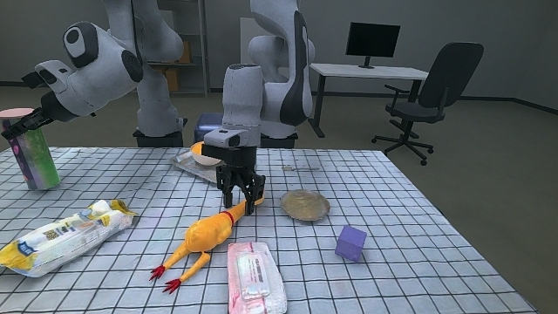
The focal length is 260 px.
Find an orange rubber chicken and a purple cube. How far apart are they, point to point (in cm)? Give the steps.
Orange rubber chicken: pixel (206, 228), depth ≈ 51.3 cm
Purple cube: pixel (355, 236), depth ≈ 53.8 cm
Offset across the image ≈ 30.8 cm
Depth offset = 53.8 - 51.3 = 2.5 cm
Straight-line distance = √(offset across the image² + depth offset²) = √(30.8² + 2.5²) = 30.9 cm
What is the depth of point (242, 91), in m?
0.53
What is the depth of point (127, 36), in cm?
67.9
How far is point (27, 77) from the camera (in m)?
0.53
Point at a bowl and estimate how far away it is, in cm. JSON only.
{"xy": [206, 161], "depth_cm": 81.2}
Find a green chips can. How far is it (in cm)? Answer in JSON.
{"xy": [40, 173], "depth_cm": 65.4}
